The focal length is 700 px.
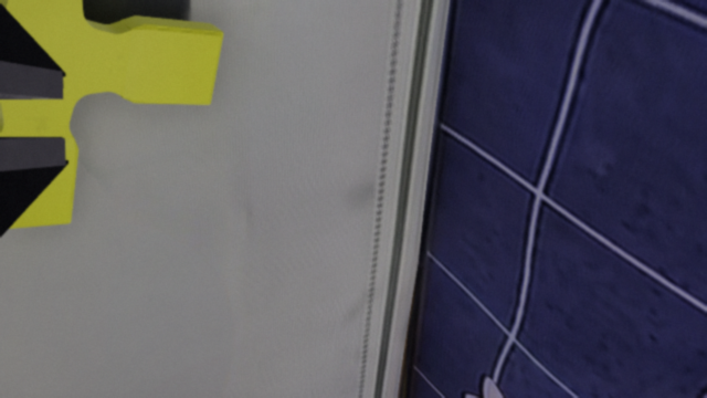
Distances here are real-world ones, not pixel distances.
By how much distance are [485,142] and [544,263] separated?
0.231 ft

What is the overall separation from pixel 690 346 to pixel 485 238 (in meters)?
0.129

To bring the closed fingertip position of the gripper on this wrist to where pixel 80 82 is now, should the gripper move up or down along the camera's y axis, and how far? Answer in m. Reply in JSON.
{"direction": "up", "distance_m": 0.023}

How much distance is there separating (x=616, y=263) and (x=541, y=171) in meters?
0.055

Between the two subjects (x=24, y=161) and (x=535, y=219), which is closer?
(x=24, y=161)

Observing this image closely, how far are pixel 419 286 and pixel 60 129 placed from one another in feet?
0.956

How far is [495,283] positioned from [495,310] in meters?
0.018

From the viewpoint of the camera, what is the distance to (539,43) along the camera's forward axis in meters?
0.319

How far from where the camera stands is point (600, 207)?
1.012 feet

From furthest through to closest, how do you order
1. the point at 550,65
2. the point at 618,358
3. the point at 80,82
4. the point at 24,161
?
the point at 618,358 > the point at 550,65 > the point at 80,82 > the point at 24,161

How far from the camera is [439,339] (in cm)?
47.6

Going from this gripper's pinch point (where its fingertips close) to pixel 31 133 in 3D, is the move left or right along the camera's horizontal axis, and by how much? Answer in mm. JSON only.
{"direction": "left", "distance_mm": 34}

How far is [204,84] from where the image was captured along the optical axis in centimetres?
26.9

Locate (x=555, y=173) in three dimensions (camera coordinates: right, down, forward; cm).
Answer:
(9.5, -1.2, 32.7)

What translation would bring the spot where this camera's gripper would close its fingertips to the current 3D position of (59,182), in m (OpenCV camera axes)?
(-0.030, 0.012, 0.100)

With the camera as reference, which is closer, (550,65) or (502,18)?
(550,65)

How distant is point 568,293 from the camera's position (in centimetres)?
35.0

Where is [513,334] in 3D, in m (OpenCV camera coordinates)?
(0.093, 0.078, 0.403)

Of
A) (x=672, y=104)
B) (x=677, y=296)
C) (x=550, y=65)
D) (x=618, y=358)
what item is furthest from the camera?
(x=618, y=358)

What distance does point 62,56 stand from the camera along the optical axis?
0.233 metres

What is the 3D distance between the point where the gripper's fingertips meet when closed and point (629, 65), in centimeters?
22.9

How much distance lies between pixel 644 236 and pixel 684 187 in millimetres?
34

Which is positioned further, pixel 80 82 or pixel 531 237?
pixel 531 237

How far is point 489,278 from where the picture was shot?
40.8cm

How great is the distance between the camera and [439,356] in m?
0.481

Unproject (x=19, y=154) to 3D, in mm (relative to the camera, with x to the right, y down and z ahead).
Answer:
(-65, -9, 135)

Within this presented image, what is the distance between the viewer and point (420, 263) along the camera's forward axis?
473 mm
